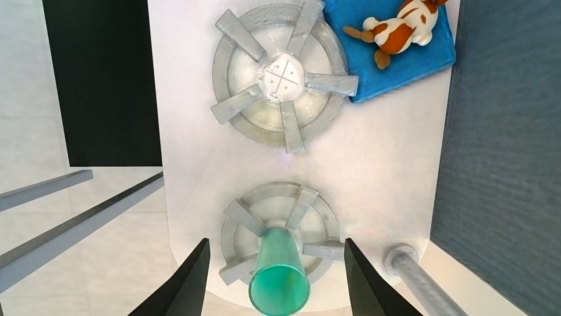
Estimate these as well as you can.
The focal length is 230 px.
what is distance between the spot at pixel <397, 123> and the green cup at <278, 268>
194 millimetres
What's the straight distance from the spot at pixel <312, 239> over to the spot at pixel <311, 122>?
132 millimetres
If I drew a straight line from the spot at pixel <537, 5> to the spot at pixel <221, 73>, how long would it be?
243 millimetres
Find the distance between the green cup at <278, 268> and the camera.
235 millimetres
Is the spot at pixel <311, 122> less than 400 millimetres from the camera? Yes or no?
yes
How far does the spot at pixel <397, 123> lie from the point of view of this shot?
244 millimetres
